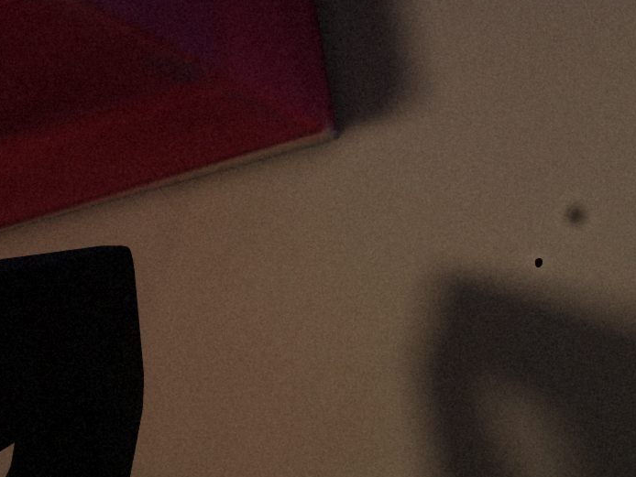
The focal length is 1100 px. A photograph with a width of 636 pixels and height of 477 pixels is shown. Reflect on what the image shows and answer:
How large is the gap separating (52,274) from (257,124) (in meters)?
0.08

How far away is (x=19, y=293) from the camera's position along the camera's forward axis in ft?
0.21

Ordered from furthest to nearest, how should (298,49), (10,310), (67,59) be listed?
(298,49) → (67,59) → (10,310)

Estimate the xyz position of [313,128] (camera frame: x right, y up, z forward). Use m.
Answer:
(-0.001, 0.015, 0.151)

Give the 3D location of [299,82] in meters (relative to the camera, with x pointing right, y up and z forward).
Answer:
(-0.003, 0.021, 0.147)

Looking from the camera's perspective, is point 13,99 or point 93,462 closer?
point 93,462

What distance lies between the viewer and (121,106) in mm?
128

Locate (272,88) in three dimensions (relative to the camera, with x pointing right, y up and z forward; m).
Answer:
(-0.006, 0.019, 0.137)

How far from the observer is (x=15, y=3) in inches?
3.59

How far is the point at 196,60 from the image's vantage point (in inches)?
4.42

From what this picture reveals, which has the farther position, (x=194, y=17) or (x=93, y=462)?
(x=194, y=17)

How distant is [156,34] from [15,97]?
18 millimetres

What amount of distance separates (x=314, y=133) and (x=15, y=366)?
3.73 inches

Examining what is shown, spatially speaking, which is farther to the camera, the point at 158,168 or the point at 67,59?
the point at 158,168

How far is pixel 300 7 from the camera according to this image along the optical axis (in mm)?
154

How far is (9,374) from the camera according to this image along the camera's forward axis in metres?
0.06

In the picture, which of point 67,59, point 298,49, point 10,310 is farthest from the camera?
point 298,49

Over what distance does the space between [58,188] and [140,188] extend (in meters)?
0.01

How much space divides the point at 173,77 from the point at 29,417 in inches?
2.25

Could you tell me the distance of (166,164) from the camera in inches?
6.13

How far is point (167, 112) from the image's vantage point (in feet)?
0.44

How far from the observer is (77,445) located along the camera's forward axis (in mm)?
79
